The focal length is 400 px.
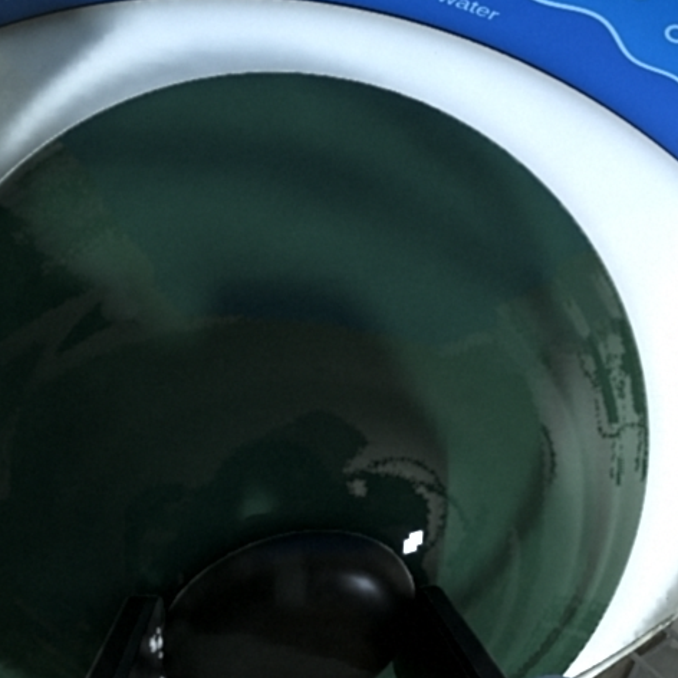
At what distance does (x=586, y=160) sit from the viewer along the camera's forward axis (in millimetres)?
106

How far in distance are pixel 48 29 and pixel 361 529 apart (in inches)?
6.10

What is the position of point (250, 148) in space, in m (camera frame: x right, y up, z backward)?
(-0.015, 0.038, -0.072)

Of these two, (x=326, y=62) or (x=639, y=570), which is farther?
(x=639, y=570)

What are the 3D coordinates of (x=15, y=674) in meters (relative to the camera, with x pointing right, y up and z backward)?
(-0.081, -0.087, -0.052)

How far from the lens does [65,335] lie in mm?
59

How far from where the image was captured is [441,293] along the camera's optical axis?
73 mm

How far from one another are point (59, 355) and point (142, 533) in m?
0.035

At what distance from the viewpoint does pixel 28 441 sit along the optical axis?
55 millimetres

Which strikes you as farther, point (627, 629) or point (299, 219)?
point (627, 629)

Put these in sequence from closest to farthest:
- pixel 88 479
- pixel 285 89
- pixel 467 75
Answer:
pixel 88 479, pixel 285 89, pixel 467 75

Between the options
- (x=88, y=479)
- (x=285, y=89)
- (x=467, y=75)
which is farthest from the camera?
(x=467, y=75)

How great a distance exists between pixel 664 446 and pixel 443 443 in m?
0.114

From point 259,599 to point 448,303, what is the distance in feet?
0.196

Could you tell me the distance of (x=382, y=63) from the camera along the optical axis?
0.093 meters

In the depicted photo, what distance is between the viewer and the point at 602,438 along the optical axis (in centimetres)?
8.6

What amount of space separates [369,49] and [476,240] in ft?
0.205

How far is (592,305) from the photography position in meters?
0.090

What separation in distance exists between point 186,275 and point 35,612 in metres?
0.078

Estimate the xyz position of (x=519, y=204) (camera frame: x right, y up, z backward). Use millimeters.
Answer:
(43, 32, -87)

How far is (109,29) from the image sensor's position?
78 millimetres

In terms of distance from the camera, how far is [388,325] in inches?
2.70
